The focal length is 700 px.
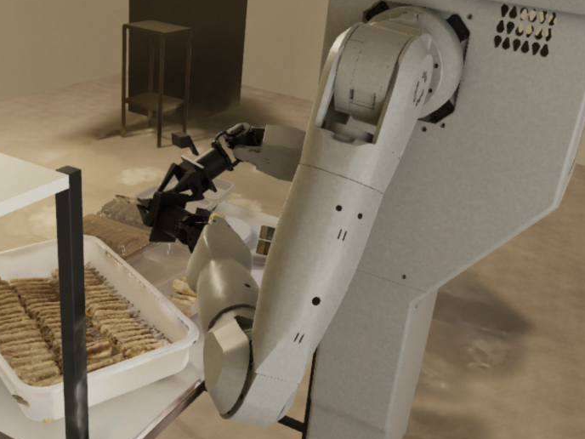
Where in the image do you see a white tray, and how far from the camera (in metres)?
(165,359), 1.182 metres

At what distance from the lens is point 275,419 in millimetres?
892

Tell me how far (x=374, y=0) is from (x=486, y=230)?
36.7 cm

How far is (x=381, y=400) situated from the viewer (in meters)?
1.208

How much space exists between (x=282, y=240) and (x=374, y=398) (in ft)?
1.603

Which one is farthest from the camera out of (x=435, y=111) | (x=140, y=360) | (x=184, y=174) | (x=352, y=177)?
(x=184, y=174)

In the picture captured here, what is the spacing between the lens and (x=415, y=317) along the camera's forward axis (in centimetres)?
115.3

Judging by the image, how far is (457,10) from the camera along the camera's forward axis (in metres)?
0.931

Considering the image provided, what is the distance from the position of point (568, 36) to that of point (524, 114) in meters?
0.114

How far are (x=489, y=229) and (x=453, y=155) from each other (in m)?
0.121

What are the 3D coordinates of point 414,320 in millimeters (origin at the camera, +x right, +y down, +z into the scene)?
(202, 166, 1152)

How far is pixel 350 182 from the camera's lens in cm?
82.8

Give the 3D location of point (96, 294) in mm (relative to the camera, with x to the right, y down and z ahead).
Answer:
(-387, 148, 1386)

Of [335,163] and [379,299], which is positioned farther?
[379,299]

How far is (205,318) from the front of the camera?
102.9cm

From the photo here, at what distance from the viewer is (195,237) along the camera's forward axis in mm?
1283

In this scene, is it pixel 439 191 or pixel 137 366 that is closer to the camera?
pixel 439 191

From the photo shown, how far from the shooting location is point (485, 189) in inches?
39.26
